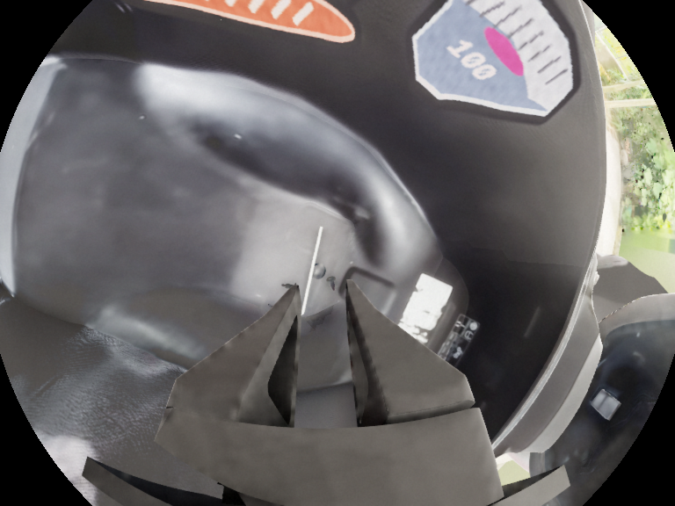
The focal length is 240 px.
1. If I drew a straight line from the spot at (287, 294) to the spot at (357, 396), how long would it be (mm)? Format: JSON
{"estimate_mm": 51}
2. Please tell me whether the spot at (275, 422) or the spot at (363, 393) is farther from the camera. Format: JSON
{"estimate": "spot at (363, 393)"}
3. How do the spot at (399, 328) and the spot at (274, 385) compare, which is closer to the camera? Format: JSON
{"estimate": "spot at (399, 328)"}
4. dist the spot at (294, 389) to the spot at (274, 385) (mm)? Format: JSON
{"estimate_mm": 10}
